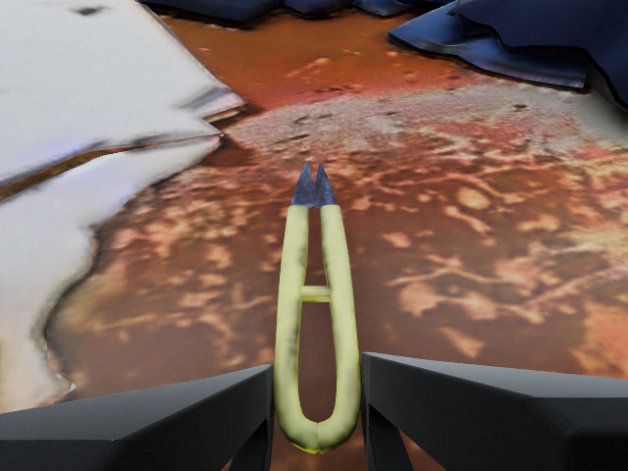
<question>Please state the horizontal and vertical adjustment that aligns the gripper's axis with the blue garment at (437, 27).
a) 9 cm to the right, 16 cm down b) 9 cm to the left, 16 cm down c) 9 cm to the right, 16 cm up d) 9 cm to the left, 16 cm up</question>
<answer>c</answer>
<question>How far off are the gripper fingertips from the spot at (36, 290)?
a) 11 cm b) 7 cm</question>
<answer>a</answer>
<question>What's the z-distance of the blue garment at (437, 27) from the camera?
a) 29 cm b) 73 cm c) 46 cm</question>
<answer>a</answer>
